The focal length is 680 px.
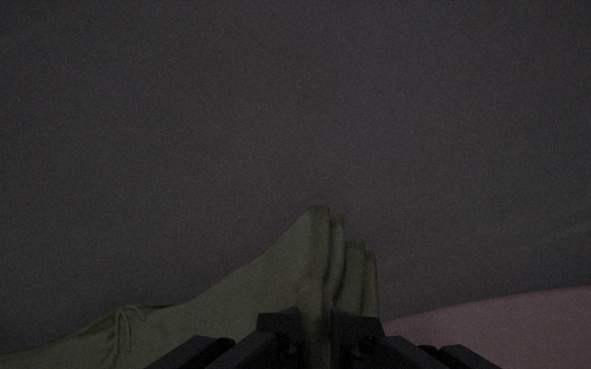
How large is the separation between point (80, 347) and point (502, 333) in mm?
199

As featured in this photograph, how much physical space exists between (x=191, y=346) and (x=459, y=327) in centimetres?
20.6

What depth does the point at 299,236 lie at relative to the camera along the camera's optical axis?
0.27m

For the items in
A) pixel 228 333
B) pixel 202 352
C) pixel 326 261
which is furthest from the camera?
pixel 228 333

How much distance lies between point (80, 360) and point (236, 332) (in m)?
0.10

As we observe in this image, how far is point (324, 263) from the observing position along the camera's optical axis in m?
0.25

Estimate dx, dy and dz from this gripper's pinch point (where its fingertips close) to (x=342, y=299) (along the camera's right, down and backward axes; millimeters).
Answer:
(12, 1, -29)

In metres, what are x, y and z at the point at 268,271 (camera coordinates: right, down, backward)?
(-0.011, 0.035, -0.272)

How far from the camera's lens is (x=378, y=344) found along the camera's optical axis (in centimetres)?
15.0

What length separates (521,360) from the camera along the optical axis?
0.29 meters

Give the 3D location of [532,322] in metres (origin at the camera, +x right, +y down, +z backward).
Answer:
(0.107, 0.062, -0.304)

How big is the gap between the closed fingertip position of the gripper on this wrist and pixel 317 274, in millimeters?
15

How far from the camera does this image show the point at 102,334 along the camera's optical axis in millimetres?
326

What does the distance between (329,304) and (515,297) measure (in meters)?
0.12

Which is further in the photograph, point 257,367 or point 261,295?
point 261,295

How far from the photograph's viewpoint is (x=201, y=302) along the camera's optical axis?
305 mm

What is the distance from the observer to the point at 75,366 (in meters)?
0.32

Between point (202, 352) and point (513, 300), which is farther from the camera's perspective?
point (513, 300)

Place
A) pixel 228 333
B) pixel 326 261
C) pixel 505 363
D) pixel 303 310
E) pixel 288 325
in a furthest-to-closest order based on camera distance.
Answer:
1. pixel 505 363
2. pixel 228 333
3. pixel 326 261
4. pixel 303 310
5. pixel 288 325

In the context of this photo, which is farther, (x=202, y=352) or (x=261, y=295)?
(x=261, y=295)

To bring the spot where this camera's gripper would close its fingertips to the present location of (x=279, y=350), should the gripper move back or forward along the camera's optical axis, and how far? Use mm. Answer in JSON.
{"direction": "back", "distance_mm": 72}

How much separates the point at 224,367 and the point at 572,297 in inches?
8.77

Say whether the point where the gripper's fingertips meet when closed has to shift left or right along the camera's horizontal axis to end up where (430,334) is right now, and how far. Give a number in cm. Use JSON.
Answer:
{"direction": "right", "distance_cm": 5.8}

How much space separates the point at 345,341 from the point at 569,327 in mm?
166

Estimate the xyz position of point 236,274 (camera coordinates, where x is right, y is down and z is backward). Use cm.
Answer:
(-2.6, 3.9, -29.4)

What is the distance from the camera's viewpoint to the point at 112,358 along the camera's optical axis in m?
0.31

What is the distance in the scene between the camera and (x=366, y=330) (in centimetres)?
18.1
